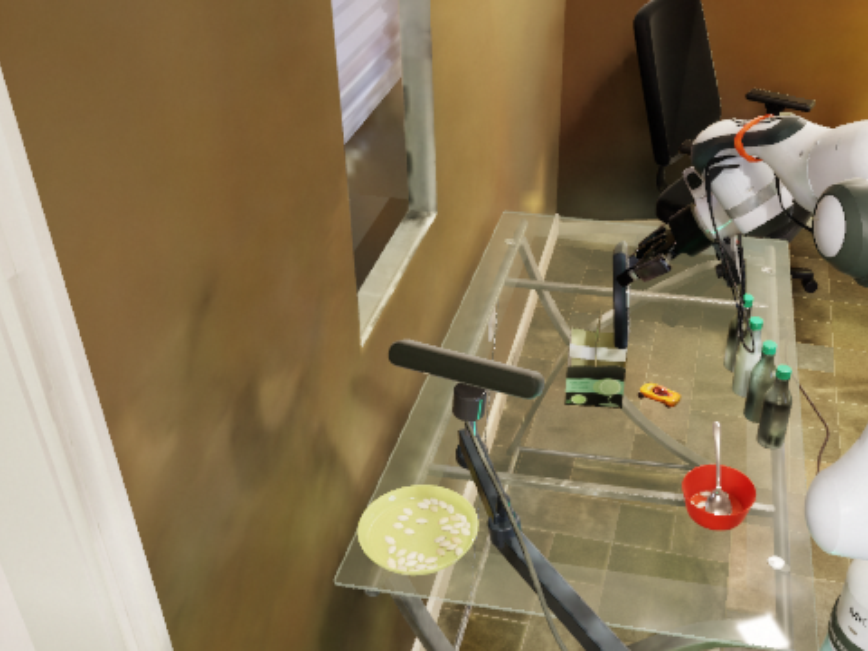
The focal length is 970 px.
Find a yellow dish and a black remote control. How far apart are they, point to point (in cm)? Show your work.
Yellow dish: pixel (387, 505), depth ≈ 157.8 cm
Black remote control: pixel (619, 295), depth ≈ 165.9 cm
Difference in the image plane ≈ 51.0 cm
Depth difference = 165.9 − 157.8 = 8.1 cm
Total distance = √(difference in the image plane² + depth difference²) = √(51.0² + 8.1²) = 51.6 cm
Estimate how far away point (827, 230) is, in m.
1.063
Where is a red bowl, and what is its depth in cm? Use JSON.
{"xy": [747, 492], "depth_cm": 160.3}
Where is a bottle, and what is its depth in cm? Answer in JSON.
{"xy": [782, 404], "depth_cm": 168.2}
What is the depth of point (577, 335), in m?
1.862
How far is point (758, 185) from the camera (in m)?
1.424
